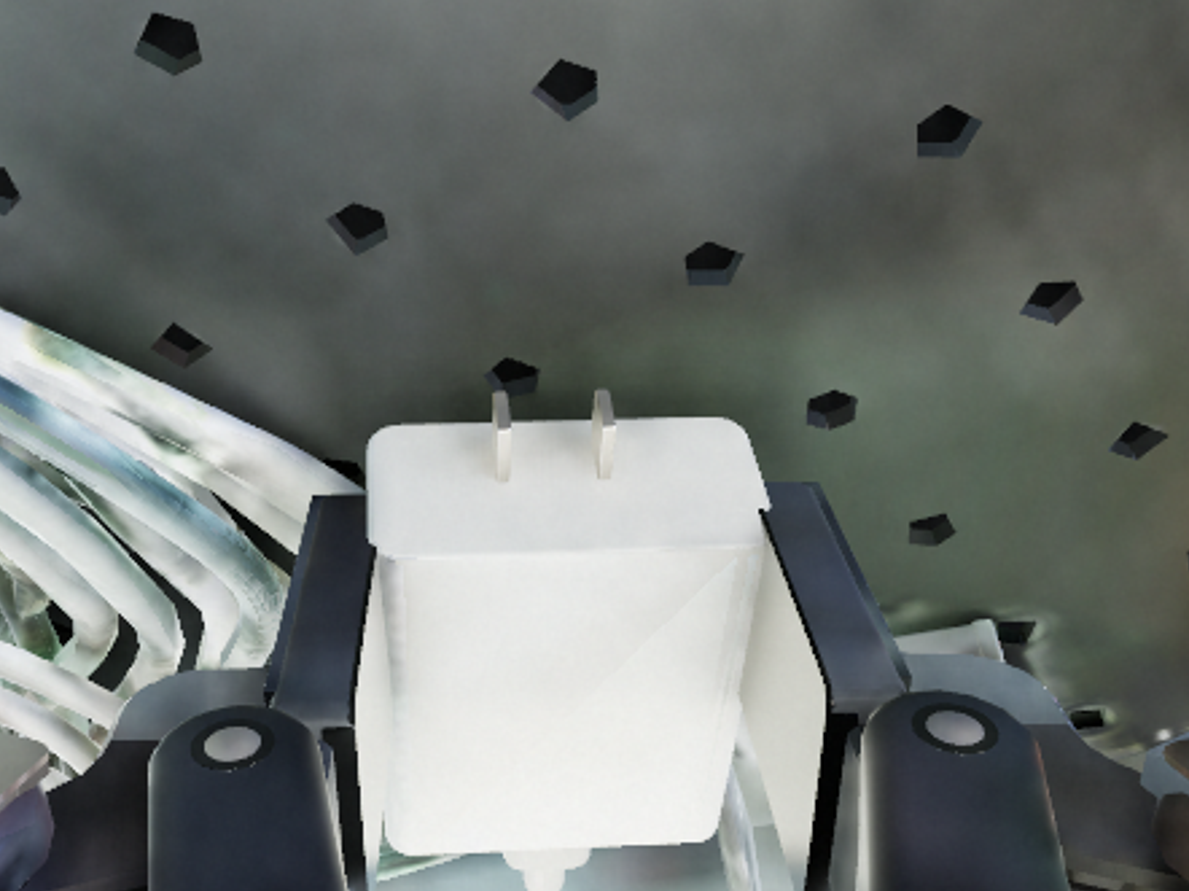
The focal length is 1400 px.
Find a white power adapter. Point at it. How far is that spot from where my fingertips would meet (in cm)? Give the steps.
Where the fingertips would meet: pixel (564, 571), depth ≈ 14.5 cm
White power adapter: pixel (609, 658), depth ≈ 13.7 cm
Forward = object depth − fingertip depth = 13.7 − 14.5 = -0.8 cm
Right of the fingertips ≈ 0.4 cm
Down from the fingertips ≈ 0.8 cm
Total distance = √(forward² + right² + down²) = √((-0.8)² + 0.4² + 0.8²) = 1.2 cm
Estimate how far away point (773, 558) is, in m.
0.125
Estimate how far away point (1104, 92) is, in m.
0.127
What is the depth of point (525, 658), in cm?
13.6
